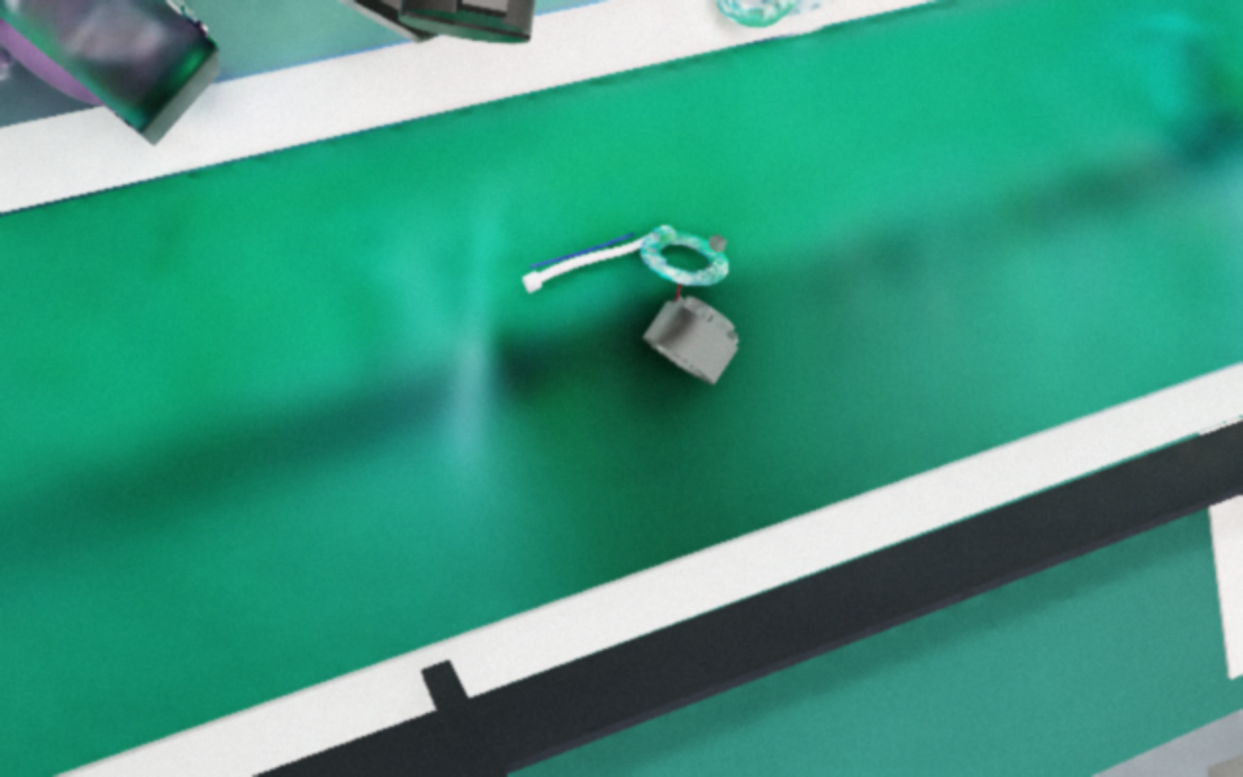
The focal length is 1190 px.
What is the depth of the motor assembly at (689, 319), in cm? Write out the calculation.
Physical span: about 9.3 cm
Edges: (687, 233), (691, 372)
Apparent span = sqrt((691 - 687)^2 + (372 - 233)^2) = 139 px
Distance from the camera = focal length * physical span / apparent span = 1190 * 9.3 / 139 = 79.6 cm
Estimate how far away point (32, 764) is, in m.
0.716
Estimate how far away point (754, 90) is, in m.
0.799
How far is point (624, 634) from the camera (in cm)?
81.8
